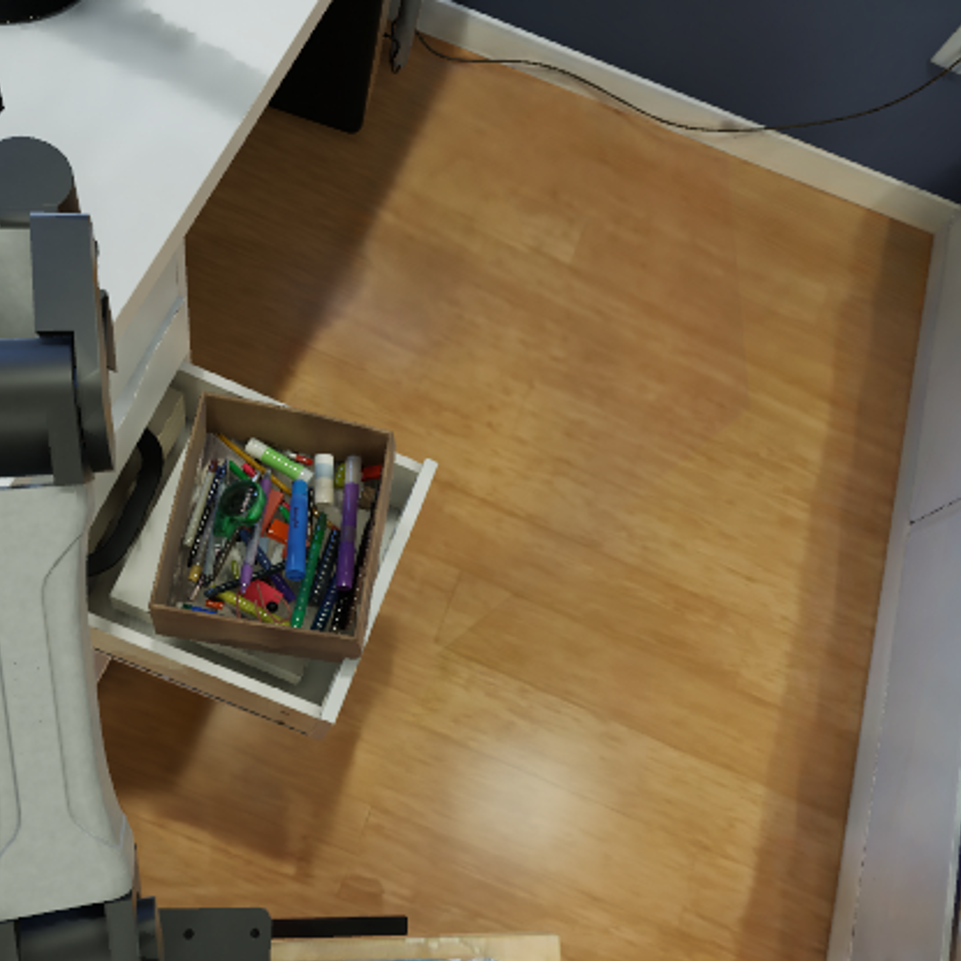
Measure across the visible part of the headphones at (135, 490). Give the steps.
Real size ≈ 16.8 cm
Opposite edges: (99, 573), (157, 440)
Size in the image = √((157 − 99)² + (573 − 440)²) = 145 px
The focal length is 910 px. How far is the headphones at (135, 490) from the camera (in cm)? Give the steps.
Distance from the camera = focal length × real size / size in the image = 910 × 16.8 / 145 = 105.4 cm
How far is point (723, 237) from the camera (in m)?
1.913
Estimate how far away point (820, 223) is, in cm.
199.3
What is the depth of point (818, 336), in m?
1.883
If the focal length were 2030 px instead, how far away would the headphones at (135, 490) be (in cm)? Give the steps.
Distance from the camera = focal length × real size / size in the image = 2030 × 16.8 / 145 = 235.2 cm
